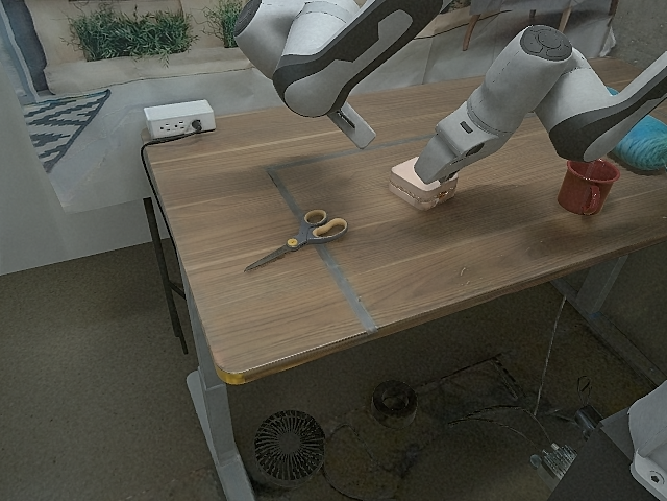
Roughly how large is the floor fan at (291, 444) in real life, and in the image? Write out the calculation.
Physical size ≈ 21.0 cm
Edges: (262, 474), (316, 420)
Size in the image = √((316 − 262)² + (474 − 420)²) = 76 px
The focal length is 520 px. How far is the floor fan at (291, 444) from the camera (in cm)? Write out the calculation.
Distance = focal length × physical size ÷ size in the image = 520 × 21.0 ÷ 76 = 143.7 cm
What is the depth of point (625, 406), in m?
1.680
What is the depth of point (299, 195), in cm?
98.3
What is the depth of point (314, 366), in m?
1.749
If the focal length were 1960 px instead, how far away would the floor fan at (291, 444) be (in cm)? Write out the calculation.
Distance = focal length × physical size ÷ size in the image = 1960 × 21.0 ÷ 76 = 541.6 cm
